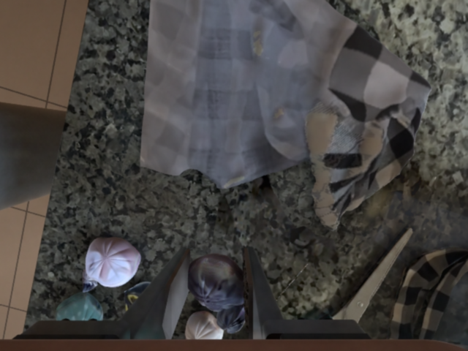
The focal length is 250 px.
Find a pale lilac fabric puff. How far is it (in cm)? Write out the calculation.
Position in the image: (116, 264)
Endpoints: (111, 237), (111, 287)
Span in the image = 287 - 237 = 50 px
Actual span ≈ 3.7 cm
Distance from the camera = focal length · actual span / span in the image = 250 · 3.7 / 50 = 18.5 cm
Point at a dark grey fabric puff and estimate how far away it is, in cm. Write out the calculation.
Position in the image: (220, 295)
Endpoints: (214, 253), (217, 324)
Span in the image = √((217 - 214)² + (324 - 253)²) = 71 px
Actual span ≈ 4.1 cm
Distance from the camera = focal length · actual span / span in the image = 250 · 4.1 / 71 = 14.4 cm
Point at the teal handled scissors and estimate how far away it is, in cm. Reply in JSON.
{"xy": [357, 308], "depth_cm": 21.9}
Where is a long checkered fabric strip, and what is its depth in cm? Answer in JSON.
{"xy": [406, 303], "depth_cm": 22.2}
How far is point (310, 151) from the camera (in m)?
0.20
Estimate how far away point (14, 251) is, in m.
1.04
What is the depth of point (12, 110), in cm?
38.9
